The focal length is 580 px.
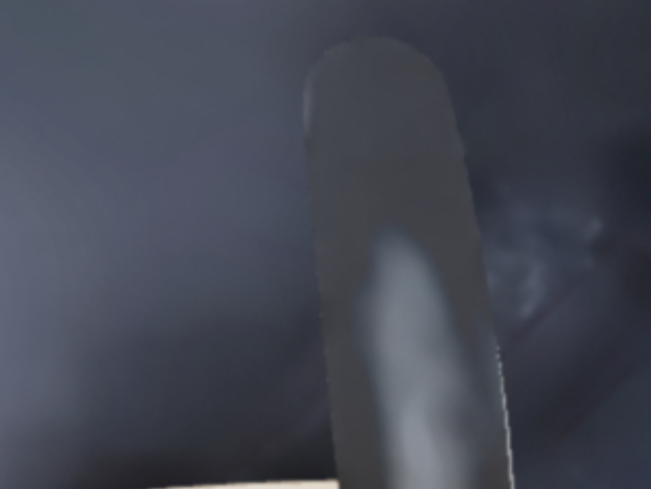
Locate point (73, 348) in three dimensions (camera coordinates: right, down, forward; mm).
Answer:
(-67, 30, 177)

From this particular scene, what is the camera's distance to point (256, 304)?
0.171 meters

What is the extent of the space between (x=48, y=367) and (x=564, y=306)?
147 millimetres

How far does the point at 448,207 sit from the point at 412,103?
0.013 meters

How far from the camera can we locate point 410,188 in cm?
7.4

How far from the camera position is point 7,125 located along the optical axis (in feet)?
0.594

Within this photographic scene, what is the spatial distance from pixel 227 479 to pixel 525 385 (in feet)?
0.301

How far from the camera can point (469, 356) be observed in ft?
0.251

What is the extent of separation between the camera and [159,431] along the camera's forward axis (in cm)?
17.3

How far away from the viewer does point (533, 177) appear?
16.4 centimetres

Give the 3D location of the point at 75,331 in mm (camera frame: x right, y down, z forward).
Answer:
(-66, 26, 177)

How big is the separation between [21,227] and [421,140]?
0.461 ft

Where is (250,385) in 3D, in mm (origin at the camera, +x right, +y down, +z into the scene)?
(-21, 41, 171)

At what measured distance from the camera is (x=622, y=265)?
0.523ft

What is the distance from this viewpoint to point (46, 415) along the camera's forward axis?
0.579 ft

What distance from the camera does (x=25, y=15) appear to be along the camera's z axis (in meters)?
0.182

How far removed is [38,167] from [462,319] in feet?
0.464

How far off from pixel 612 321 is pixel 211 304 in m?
0.117
